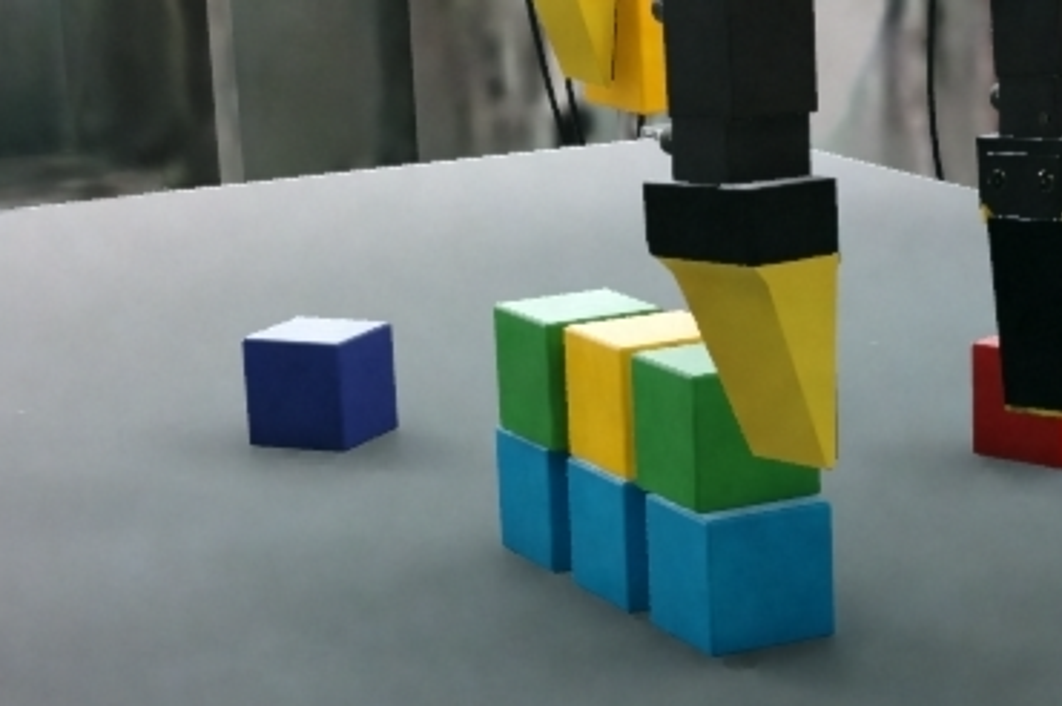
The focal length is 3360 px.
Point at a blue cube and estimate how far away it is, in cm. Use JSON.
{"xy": [747, 606], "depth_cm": 70.7}
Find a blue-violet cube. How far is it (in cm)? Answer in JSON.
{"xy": [305, 365], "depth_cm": 89.2}
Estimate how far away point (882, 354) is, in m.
0.994
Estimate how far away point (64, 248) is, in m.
1.215
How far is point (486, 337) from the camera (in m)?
1.037
